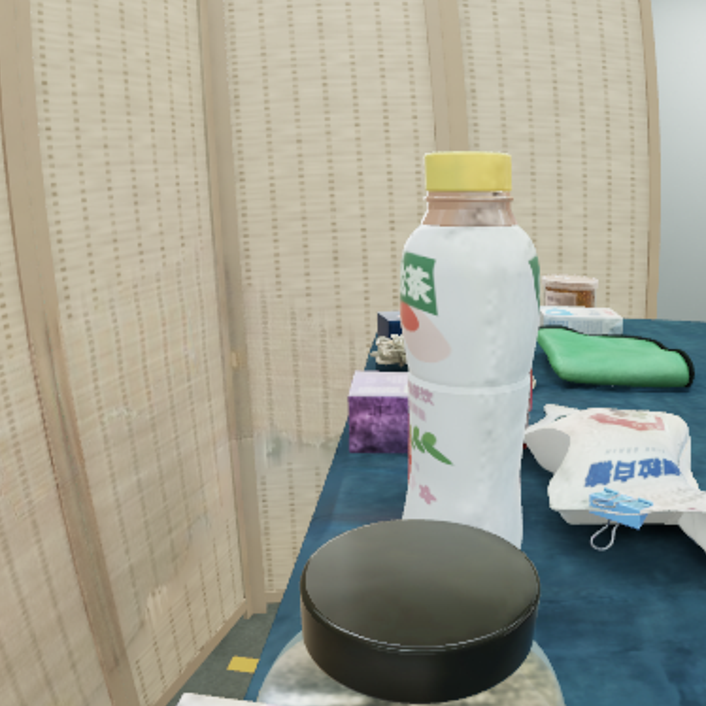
Taking depth into account, the white drink bottle at (484, 376) and the spot at pixel (597, 427) are 16 centimeters apart.
In this image, the depth of the spot at pixel (597, 427) is roughly 40 centimeters.
In this photo, of the white food bag at (576, 440) and the spot at pixel (138, 565), the more distant one is the spot at pixel (138, 565).
The estimated depth of the white drink bottle at (484, 376) from the camera is 29 centimeters.
